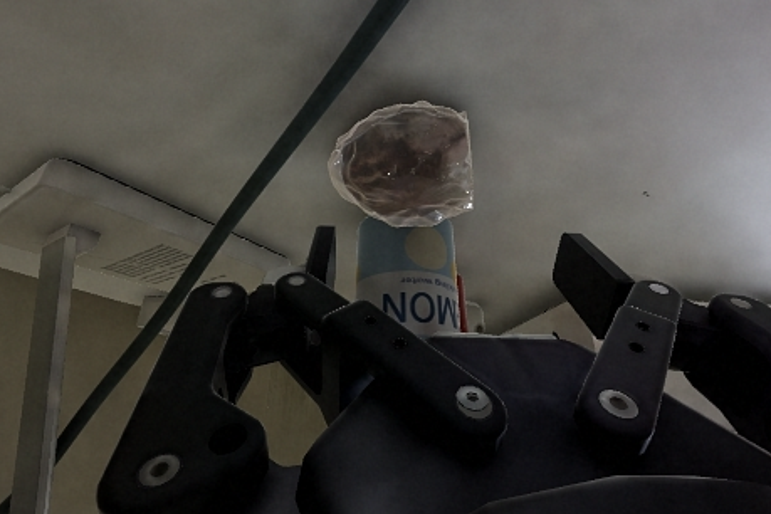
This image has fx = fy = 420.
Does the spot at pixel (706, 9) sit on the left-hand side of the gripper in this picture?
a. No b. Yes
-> a
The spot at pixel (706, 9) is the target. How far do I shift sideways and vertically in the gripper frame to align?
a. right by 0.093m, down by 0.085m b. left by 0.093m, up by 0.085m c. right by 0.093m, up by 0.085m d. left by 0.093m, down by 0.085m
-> c
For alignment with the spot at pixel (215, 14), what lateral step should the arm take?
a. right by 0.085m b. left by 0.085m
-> b
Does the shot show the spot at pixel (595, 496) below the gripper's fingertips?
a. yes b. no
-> a
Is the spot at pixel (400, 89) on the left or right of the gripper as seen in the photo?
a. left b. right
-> a
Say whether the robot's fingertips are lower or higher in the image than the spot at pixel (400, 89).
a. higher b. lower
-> b
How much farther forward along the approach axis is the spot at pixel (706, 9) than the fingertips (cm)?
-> 1.0cm
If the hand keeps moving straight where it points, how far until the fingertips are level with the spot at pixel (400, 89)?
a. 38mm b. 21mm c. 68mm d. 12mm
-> a
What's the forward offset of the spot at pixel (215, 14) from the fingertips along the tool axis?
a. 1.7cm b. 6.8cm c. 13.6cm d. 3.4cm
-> a
